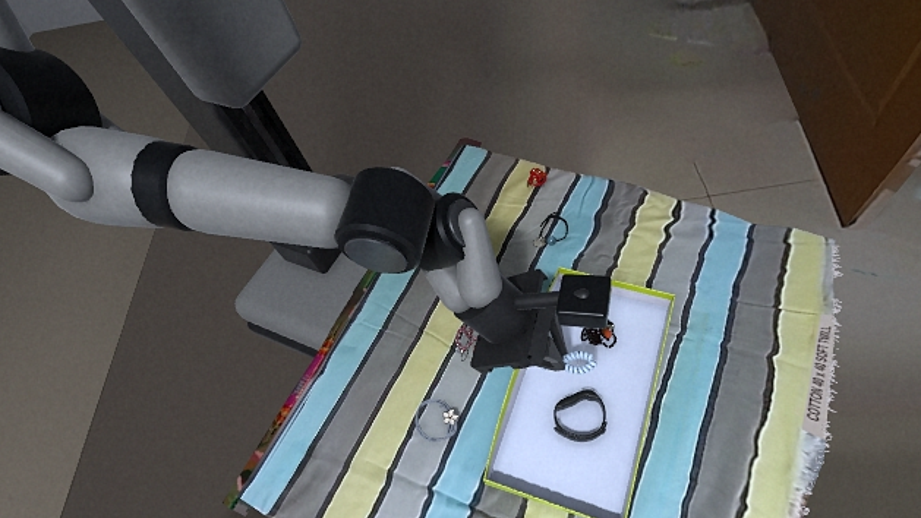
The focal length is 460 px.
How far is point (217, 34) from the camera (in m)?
0.584
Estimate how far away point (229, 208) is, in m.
0.329
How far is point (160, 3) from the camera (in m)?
0.528
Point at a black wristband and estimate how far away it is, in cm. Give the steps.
Pixel: (565, 403)
Endpoints: (580, 391), (580, 441)
Span in pixels = 441 − 391 = 50 px
Physical span ≈ 5.8 cm
Depth = focal length × physical span ÷ span in pixels = 460 × 5.8 ÷ 50 = 53.4 cm
